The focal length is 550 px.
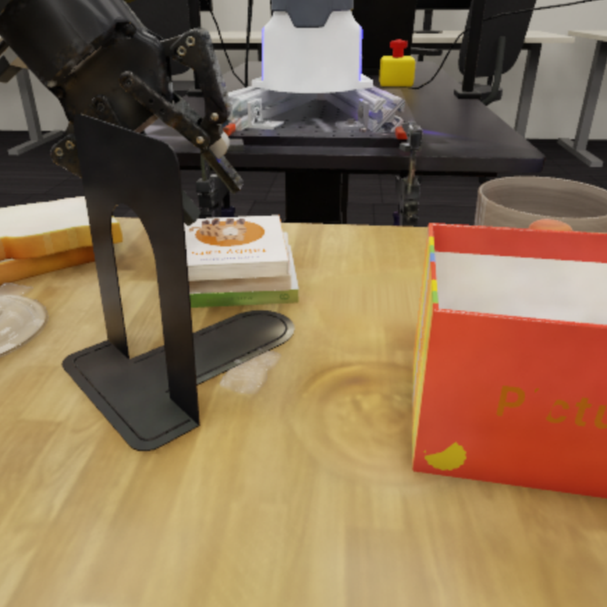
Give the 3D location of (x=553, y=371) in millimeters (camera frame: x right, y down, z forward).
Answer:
(106, 29, 237)

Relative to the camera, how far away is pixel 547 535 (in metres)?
0.249

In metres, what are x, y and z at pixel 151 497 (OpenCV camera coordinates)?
(-0.074, 0.093, 0.265)

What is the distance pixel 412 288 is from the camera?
1.490 ft

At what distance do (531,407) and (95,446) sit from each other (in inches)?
8.68

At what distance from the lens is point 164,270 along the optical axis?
0.279 m

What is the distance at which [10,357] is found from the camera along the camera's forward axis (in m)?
0.367

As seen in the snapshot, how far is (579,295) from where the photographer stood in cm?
32.7

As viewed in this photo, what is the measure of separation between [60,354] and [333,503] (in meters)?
0.217

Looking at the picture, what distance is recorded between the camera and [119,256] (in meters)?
0.509

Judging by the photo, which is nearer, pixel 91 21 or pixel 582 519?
pixel 582 519

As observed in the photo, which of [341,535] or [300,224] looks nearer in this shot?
[341,535]

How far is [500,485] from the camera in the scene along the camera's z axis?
27.4cm

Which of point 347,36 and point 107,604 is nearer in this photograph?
point 107,604

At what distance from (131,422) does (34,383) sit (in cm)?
8.2

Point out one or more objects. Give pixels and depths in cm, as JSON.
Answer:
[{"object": "black bookend", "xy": [146, 415], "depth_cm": 31.3}, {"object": "book", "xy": [286, 281], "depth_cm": 42.0}]

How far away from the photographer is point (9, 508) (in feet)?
0.850
